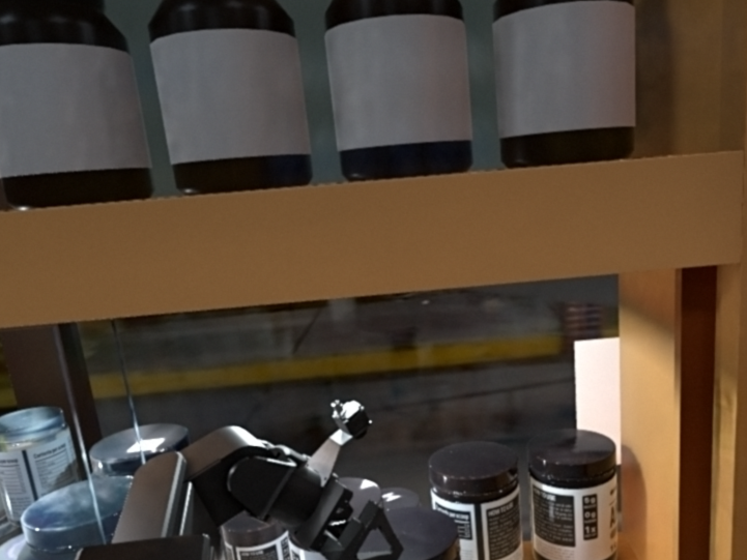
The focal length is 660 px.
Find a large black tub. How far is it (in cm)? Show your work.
Position in the image: (567, 529)
Edges: (530, 520), (617, 518)
Span in the image = sqrt((617 - 530)**2 + (520 - 518)**2) = 87 px
Physical span ~ 12.1 cm
Depth = focal length * physical span / span in the image = 660 * 12.1 / 87 = 91.8 cm
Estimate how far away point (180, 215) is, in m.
0.55
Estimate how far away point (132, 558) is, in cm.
41.7
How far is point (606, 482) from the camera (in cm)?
89.9
